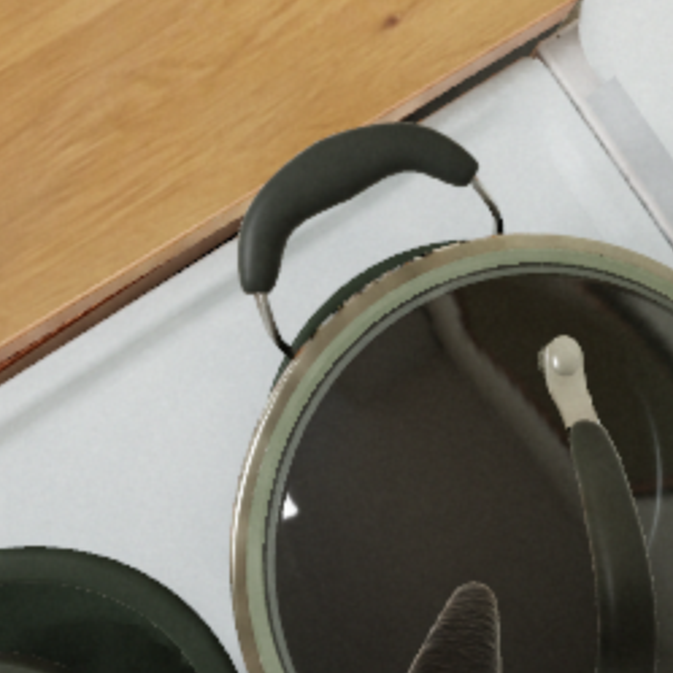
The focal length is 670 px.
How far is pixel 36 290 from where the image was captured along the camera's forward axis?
11.31 inches

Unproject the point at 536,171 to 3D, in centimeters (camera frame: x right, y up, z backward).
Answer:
(9.8, 8.1, -30.9)

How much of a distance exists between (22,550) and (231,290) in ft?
0.438

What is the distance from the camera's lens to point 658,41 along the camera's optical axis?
257 millimetres

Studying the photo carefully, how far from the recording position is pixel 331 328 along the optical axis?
19.1 centimetres

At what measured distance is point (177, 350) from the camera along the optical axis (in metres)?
0.309

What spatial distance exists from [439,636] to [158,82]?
246 millimetres

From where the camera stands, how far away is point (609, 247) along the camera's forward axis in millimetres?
190

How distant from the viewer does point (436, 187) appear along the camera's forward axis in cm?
30.9

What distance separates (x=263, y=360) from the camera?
1.015ft

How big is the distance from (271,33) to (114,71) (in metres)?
0.066

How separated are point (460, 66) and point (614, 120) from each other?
8.4 centimetres

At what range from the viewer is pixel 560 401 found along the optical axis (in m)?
0.170

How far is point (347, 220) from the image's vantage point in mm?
307

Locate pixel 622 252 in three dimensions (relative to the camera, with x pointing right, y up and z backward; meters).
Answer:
(0.087, 0.026, -0.190)

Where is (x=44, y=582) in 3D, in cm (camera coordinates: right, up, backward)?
(-11.6, -9.7, -30.9)
